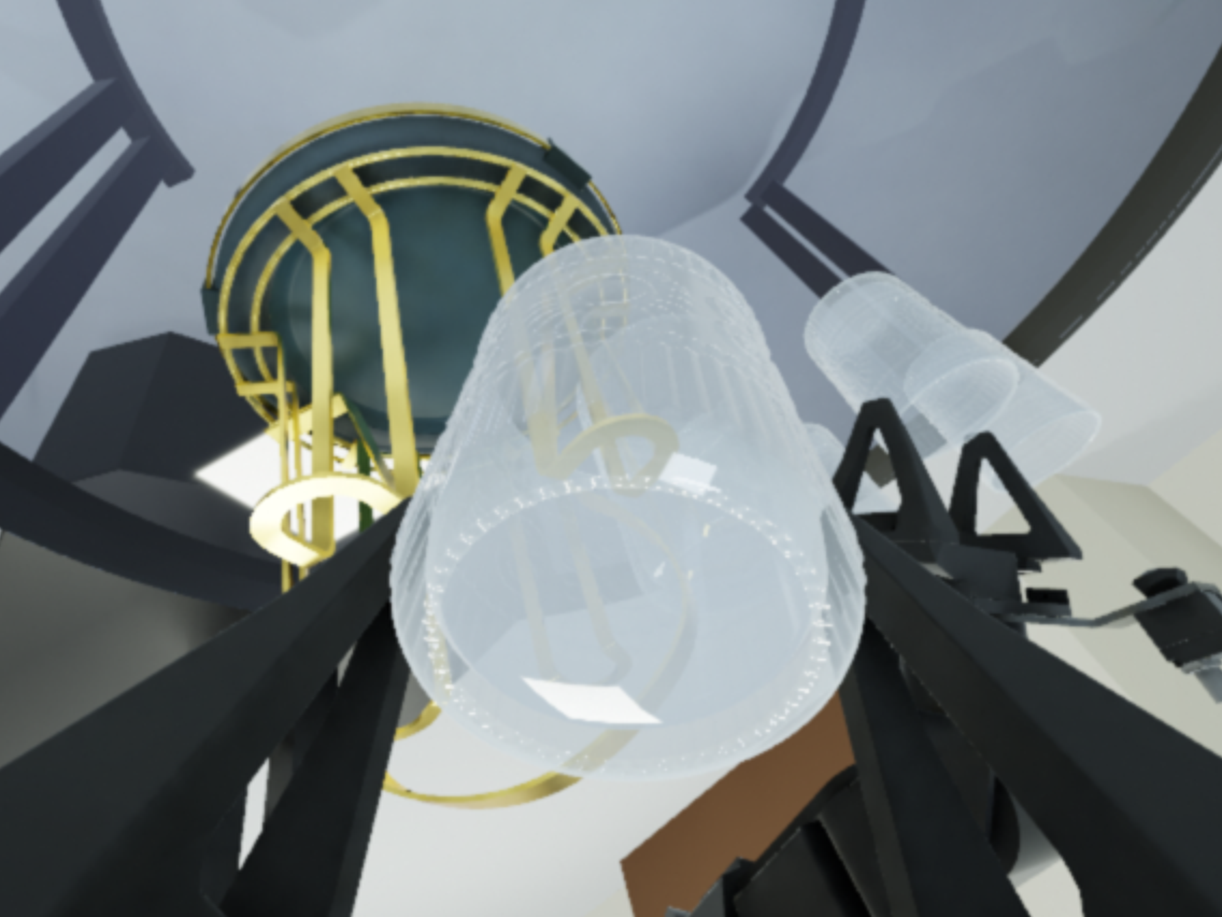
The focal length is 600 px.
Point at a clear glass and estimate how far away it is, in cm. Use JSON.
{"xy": [706, 537], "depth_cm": 8.0}
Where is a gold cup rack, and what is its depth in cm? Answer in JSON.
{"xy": [399, 487], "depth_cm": 16.0}
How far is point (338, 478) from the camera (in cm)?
13.5
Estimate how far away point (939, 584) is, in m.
0.079
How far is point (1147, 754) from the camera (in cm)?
5.2
